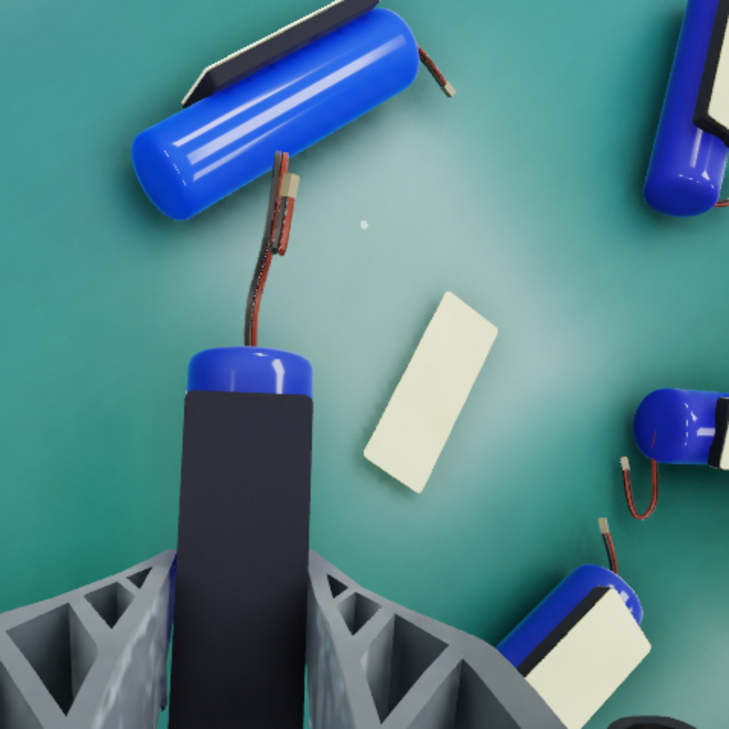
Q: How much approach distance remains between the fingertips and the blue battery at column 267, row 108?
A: 2.5 inches
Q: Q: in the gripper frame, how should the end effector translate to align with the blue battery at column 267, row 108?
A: right by 0.2 inches / up by 2.7 inches
